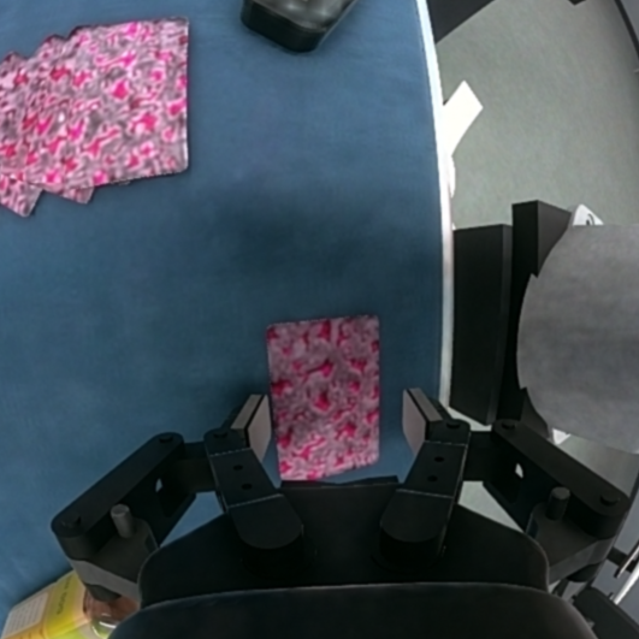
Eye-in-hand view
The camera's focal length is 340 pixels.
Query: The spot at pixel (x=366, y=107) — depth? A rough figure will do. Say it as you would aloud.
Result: Six inches
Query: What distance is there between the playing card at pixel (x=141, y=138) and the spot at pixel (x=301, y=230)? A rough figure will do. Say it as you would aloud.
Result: Three inches
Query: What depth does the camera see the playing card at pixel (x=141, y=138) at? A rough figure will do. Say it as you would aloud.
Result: Five inches
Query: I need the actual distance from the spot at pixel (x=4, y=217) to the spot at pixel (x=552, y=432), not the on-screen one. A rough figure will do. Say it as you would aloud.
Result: Fourteen inches
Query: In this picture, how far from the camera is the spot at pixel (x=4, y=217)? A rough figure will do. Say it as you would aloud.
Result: Four inches
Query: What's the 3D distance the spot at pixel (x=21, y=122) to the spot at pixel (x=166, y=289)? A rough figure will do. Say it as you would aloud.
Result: Five inches
